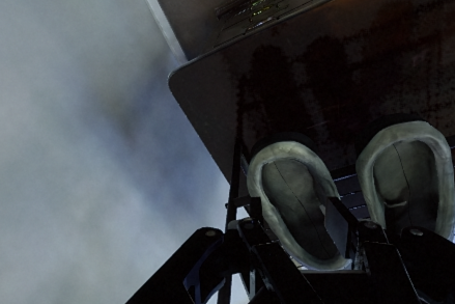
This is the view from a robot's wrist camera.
Sideways, where's pixel <350, 152> compared to the fingertips in centimetres? Number only. Use signs: + is left. -16.1
the move, not forward, that aims the claw at pixel <326, 53> in centimetres? Number only. Count left and down as positive. -8.4, -13.1
Tell me how much farther the gripper must advance to line up with pixel <326, 53>. Measure in centimetres. Number only. 23.9
